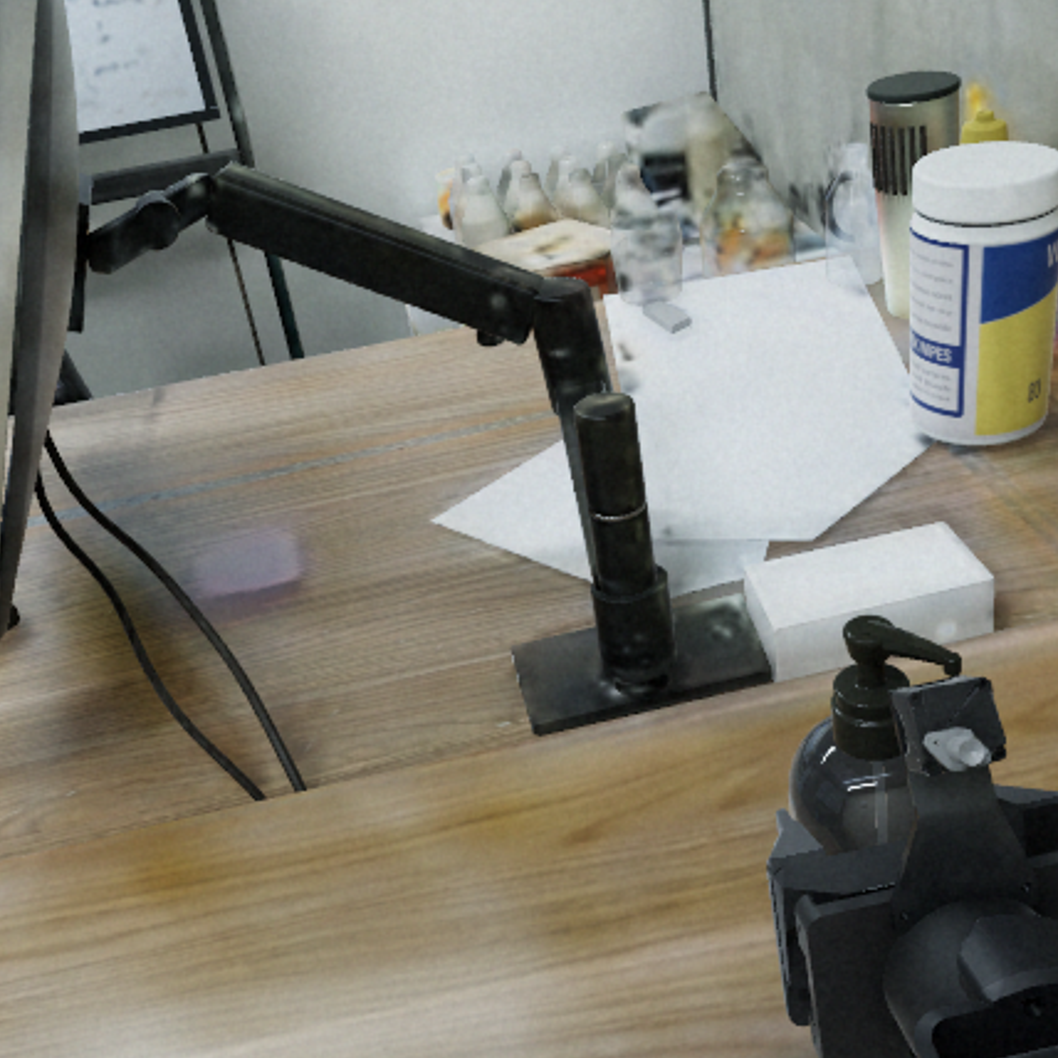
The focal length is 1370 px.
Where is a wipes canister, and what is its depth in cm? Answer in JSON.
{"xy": [992, 354], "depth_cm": 102.5}
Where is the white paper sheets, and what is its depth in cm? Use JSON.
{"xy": [779, 441], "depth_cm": 111.9}
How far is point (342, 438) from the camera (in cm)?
126.0
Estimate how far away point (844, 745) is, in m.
0.490
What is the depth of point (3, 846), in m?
0.827
